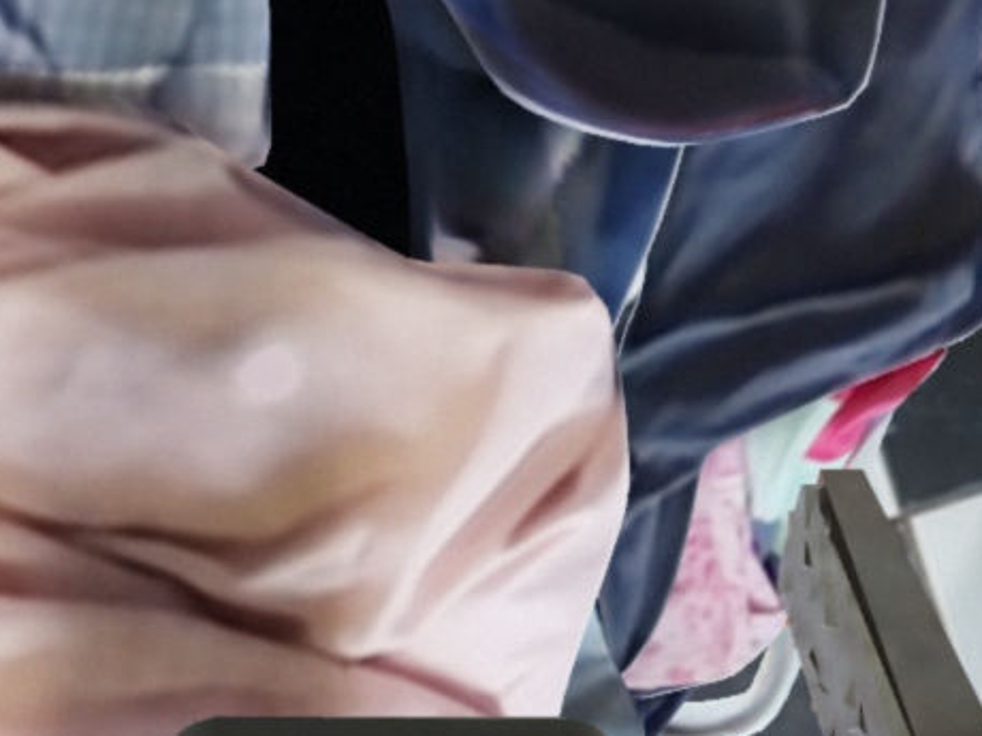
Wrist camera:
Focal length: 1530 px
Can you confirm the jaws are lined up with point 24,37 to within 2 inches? no
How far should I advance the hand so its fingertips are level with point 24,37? around 7.5 inches
